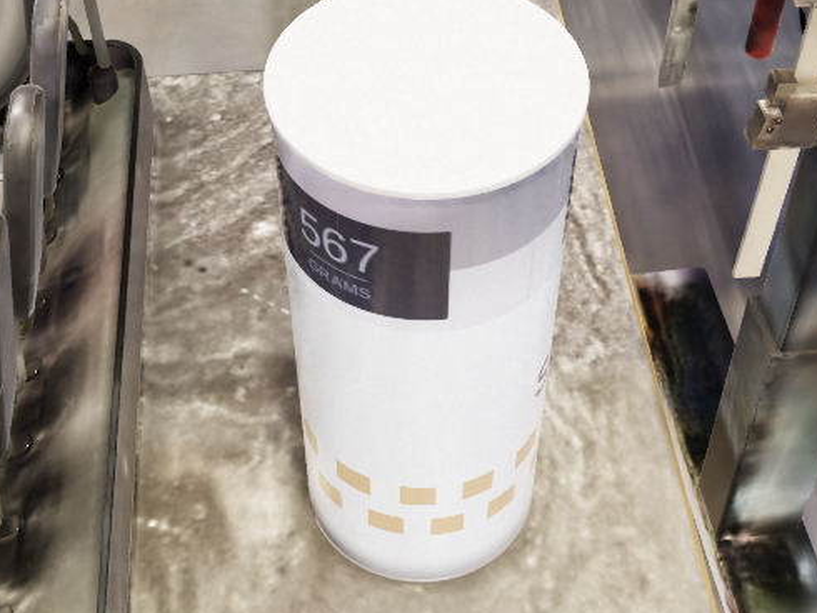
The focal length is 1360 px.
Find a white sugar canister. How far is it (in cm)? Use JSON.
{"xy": [394, 318], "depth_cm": 32.8}
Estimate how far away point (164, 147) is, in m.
0.56
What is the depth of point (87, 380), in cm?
44.1
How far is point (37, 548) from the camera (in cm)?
41.0
